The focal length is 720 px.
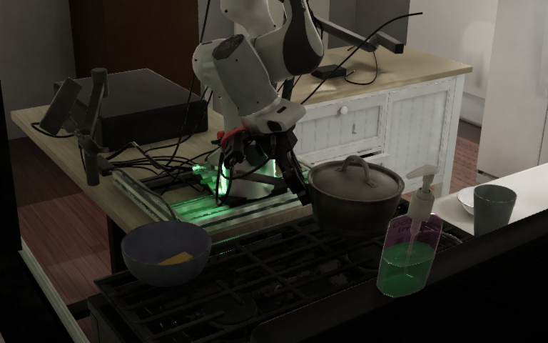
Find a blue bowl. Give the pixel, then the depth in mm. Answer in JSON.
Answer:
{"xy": [195, 240], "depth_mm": 1425}

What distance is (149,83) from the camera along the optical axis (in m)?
2.446

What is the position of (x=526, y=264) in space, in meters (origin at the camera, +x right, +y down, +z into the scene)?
(0.366, 0.134, 1.037)

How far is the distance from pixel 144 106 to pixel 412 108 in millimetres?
1161

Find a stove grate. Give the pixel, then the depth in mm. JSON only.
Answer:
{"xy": [105, 284], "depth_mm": 1343}

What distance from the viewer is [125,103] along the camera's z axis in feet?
7.376

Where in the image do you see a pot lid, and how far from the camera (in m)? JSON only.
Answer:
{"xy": [378, 181], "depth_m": 1.427}

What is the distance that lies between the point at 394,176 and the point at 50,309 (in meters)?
0.720

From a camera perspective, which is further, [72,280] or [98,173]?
[72,280]

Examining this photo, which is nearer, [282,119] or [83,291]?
[282,119]

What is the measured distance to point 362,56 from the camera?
3.060m

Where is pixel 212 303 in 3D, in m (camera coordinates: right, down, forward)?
(-0.117, 0.249, 1.352)

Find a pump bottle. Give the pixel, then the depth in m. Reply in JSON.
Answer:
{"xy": [404, 271], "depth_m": 0.869}

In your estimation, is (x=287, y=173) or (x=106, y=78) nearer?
(x=287, y=173)

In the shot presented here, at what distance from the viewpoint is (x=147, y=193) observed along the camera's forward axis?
6.054 feet

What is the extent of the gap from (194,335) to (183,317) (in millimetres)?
62

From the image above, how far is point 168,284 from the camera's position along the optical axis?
1309 mm

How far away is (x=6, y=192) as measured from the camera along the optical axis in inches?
55.22

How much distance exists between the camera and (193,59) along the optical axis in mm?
1673

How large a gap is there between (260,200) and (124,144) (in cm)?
57.5

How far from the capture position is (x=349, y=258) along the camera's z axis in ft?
4.964
